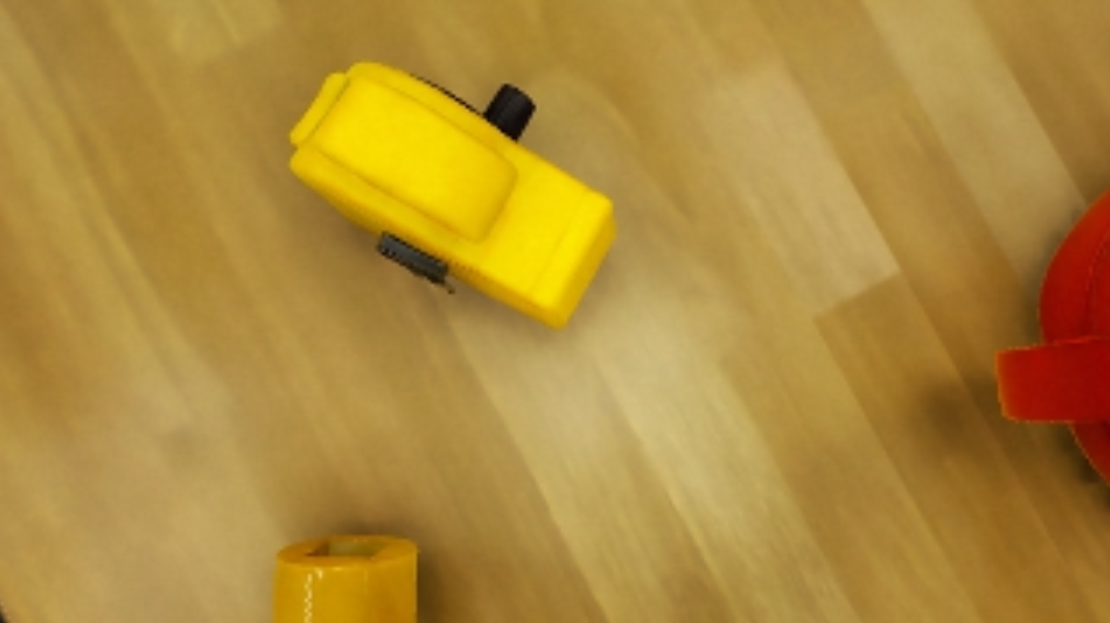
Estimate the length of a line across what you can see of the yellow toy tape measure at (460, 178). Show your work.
True size ≈ 6.2 cm
Endpoints: (319, 98), (602, 259)
Size in the image = √((602 − 319)² + (259 − 98)²) = 326 px
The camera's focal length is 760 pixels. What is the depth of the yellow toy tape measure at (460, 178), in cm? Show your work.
Depth = focal length × true size / size in the image = 760 × 6.2 / 326 = 14.5 cm
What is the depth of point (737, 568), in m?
0.187
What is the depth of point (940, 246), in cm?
19.7
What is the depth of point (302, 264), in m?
0.185
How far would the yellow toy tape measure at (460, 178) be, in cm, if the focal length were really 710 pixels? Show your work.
Depth = focal length × true size / size in the image = 710 × 6.2 / 326 = 13.5 cm
